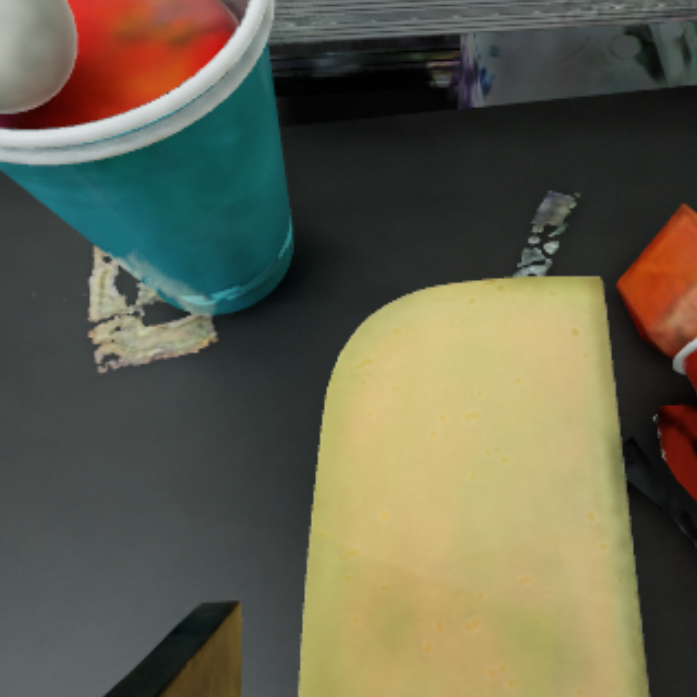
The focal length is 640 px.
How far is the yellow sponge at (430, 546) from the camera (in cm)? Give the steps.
Physical size ≈ 7.6 cm
Edges: (309, 546), (633, 546)
Size in the image = 633 - 309 = 324 px
Depth = focal length · physical size / size in the image = 640 · 7.6 / 324 = 15.0 cm
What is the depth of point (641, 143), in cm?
29.5
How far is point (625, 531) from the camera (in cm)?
14.7
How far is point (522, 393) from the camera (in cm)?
16.2
